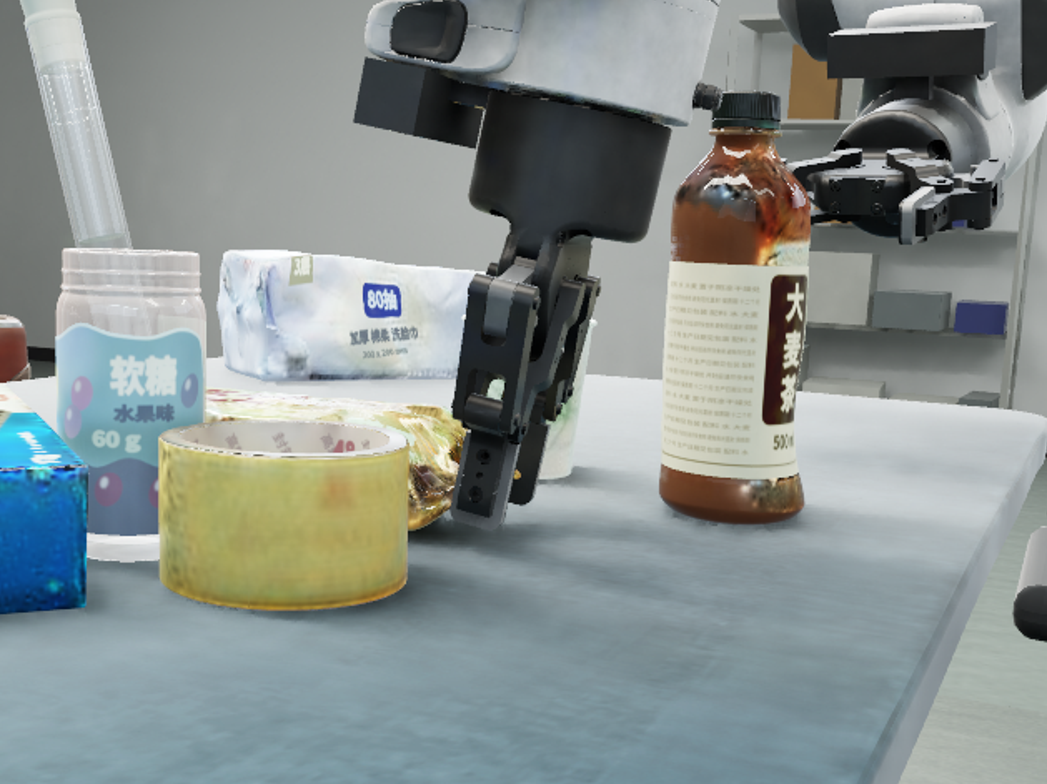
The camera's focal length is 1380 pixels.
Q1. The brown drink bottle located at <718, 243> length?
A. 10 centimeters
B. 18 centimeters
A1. B

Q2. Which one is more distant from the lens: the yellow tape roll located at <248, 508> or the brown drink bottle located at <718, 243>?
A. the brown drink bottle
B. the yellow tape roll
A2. A

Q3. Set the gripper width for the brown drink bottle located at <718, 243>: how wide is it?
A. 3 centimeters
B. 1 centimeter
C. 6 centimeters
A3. C

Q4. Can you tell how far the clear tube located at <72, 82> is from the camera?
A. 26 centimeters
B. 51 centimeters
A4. B

